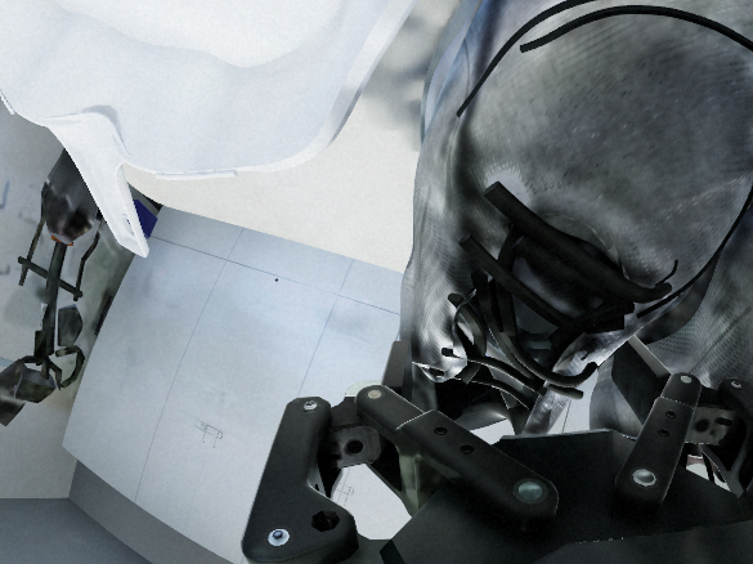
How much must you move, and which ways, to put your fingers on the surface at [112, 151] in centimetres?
left 19, up 10 and forward 1
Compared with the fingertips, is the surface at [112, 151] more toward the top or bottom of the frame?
top
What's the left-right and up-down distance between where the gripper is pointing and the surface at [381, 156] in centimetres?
left 6 and up 8
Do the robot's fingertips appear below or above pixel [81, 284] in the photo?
below
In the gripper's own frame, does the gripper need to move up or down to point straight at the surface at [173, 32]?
up
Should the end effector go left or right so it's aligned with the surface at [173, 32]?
left
